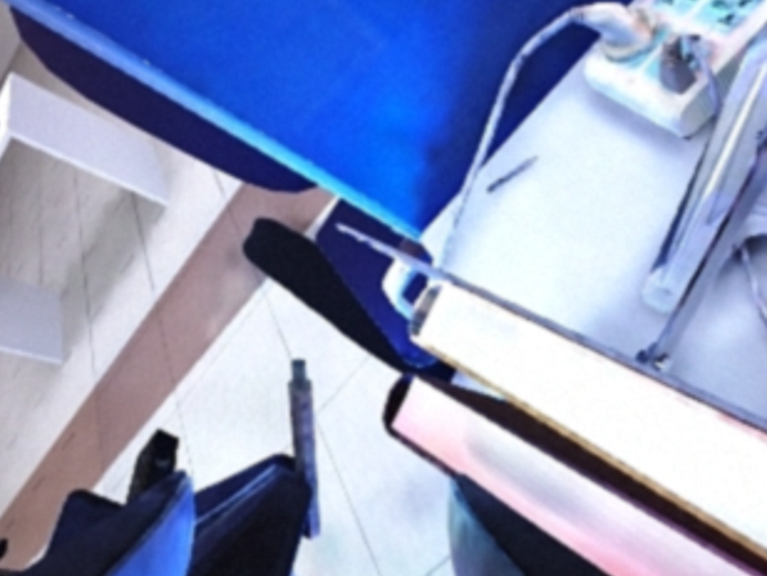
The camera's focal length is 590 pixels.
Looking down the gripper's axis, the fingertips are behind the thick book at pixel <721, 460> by 1 inch.
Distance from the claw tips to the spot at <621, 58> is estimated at 17 inches.
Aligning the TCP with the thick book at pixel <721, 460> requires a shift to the right.
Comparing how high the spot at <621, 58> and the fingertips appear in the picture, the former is higher.
